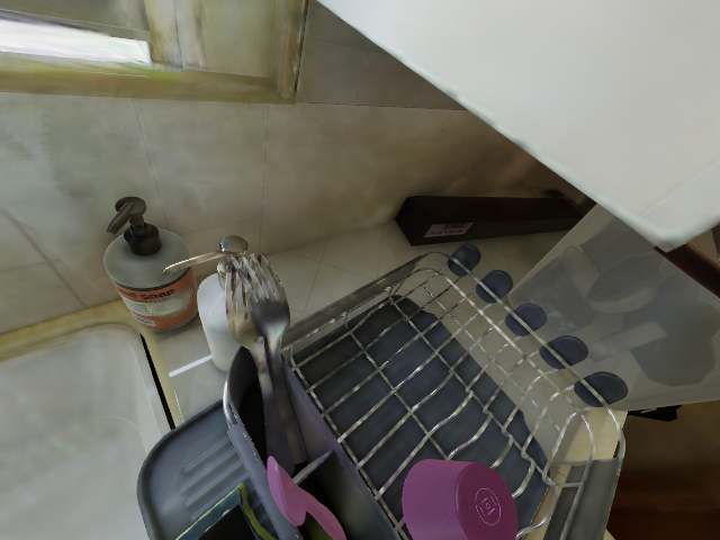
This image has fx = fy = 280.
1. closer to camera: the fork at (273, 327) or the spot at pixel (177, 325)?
The fork at (273, 327).
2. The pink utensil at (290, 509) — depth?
6.3 inches.
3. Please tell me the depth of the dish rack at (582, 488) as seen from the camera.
11.8 inches.
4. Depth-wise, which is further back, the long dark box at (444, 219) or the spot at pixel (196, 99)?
The long dark box at (444, 219).
